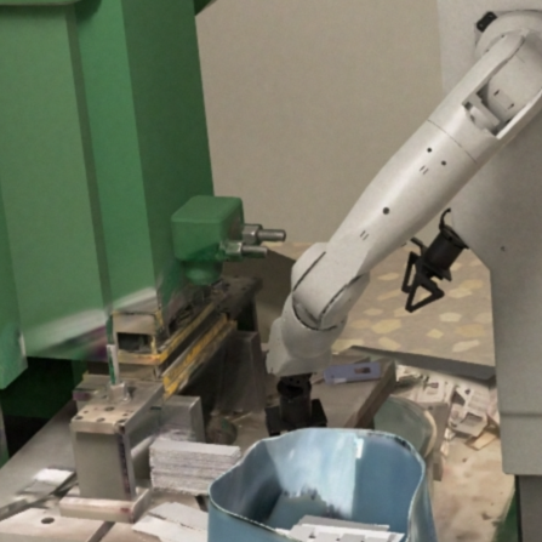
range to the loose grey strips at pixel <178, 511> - 3.88 m.
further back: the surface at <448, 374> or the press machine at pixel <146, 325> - The surface at <448, 374>.
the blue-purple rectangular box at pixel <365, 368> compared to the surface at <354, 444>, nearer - The surface at <354, 444>.
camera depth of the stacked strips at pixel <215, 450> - 3.91 m.
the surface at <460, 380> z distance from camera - 5.78 m.
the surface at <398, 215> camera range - 3.40 m.
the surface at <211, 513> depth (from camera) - 3.34 m.
